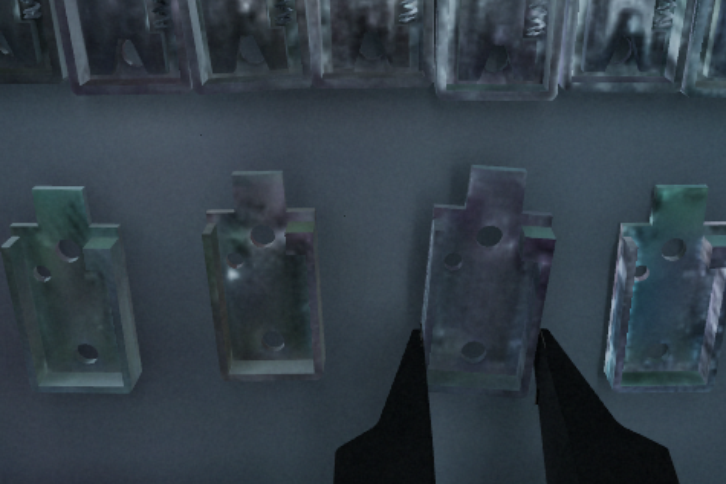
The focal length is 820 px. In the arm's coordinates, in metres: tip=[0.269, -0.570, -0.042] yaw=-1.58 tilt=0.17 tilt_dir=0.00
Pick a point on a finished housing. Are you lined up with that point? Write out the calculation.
Finished housing: at (93, 17)
Where the gripper would land: (467, 302)
Gap right in the image ≈ -0.057 m
Gap up in the image ≈ 0.051 m
Image right, in the arm's axes = (cos(yaw), sin(yaw)) = (cos(-1.58), sin(-1.58)) = (-0.009, -1.000)
Image up, in the arm's axes = (-sin(yaw), cos(yaw)) = (1.000, -0.009)
Move = gap right · image right + gap up · image up = -0.057 · (-0.009, -1.000) + 0.051 · (1.000, -0.009) = (0.052, 0.057) m
Target = tip + move = (0.269, -0.570) + (0.052, 0.057) = (0.321, -0.513) m
Distance to move = √(0.052² + 0.057²) = 0.077 m
Lined up (within 0.02 m)? 0.077 ≥ 0.02, so no
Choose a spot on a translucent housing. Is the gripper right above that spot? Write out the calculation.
Translucent housing: at (705, 266)
Where the gripper would land: (467, 302)
Gap right in the image ≈ 0.041 m
Gap up in the image ≈ 0.008 m
Image right, in the arm's axes = (cos(yaw), sin(yaw)) = (cos(-1.58), sin(-1.58)) = (-0.009, -1.000)
Image up, in the arm's axes = (-sin(yaw), cos(yaw)) = (1.000, -0.009)
Move = gap right · image right + gap up · image up = 0.041 · (-0.009, -1.000) + 0.008 · (1.000, -0.009) = (0.008, -0.041) m
Target = tip + move = (0.269, -0.570) + (0.008, -0.041) = (0.277, -0.611) m
Distance to move = √(0.008² + (-0.041)²) = 0.042 m
Lined up (within 0.02 m)? 0.042 ≥ 0.02, so no
